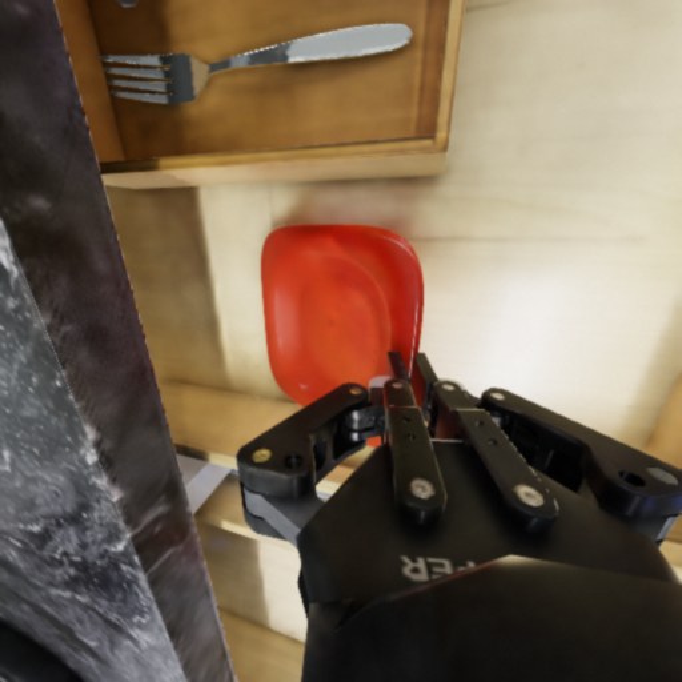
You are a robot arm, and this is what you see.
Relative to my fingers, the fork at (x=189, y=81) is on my left.
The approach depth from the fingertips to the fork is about 8.6 centimeters.
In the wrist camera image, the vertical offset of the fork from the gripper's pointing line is 16.9 centimeters up.
